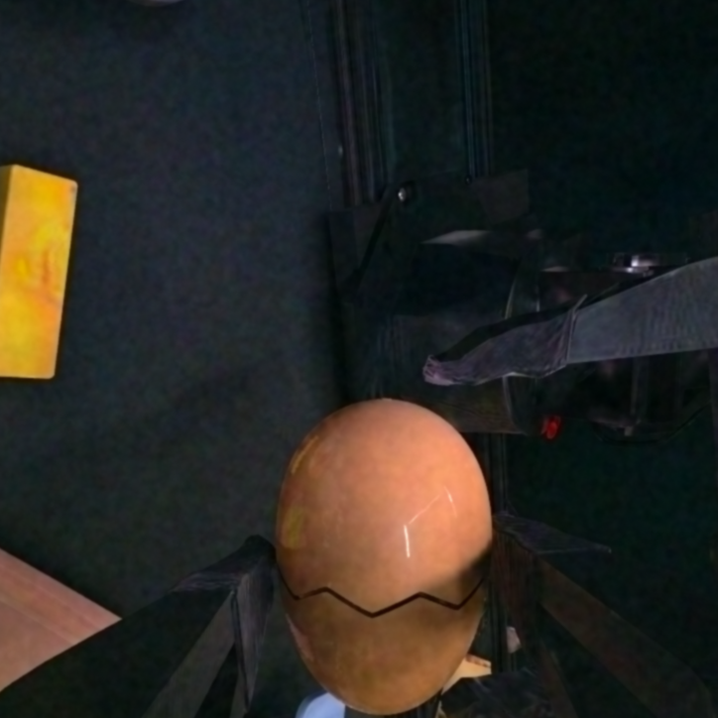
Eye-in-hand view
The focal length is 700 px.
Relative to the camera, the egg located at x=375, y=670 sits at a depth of 0.12 m.
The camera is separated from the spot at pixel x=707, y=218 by 0.19 m.
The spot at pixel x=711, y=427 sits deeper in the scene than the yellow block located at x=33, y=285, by 0.31 m.
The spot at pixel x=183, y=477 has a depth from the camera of 0.34 m.
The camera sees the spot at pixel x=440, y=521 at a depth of 0.12 m.
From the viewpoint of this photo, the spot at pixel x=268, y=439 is 0.39 m away.
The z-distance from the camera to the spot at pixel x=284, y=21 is 0.37 m.
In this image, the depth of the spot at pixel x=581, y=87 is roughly 0.56 m.
